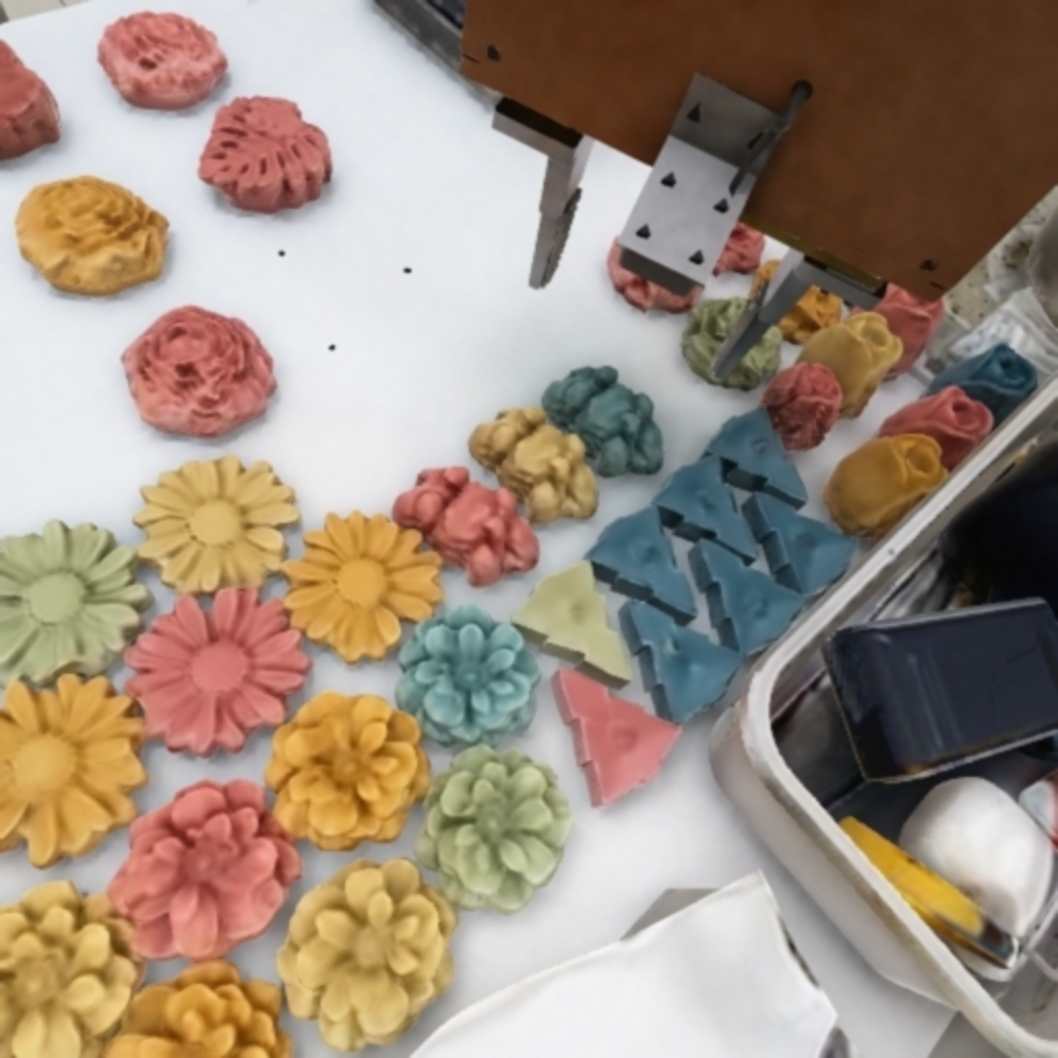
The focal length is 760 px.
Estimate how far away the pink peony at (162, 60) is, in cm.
35.3
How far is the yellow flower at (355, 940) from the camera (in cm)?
21.8
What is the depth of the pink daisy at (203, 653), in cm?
26.0
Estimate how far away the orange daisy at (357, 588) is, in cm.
27.5
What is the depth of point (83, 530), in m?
0.27
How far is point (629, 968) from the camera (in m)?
0.20
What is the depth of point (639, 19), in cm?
19.1
